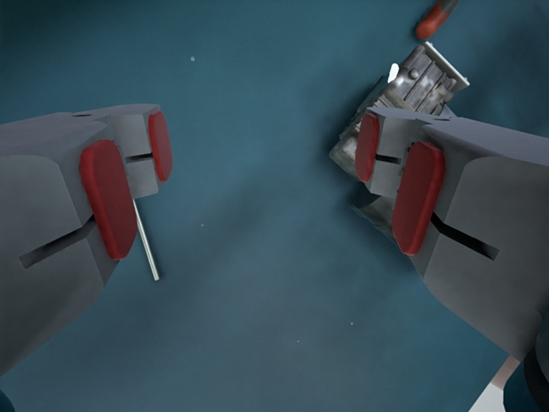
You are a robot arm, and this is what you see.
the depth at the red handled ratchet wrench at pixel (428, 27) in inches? 12.2 inches.
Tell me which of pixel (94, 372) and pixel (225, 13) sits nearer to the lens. Pixel (94, 372).
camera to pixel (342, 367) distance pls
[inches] 11.4 inches.
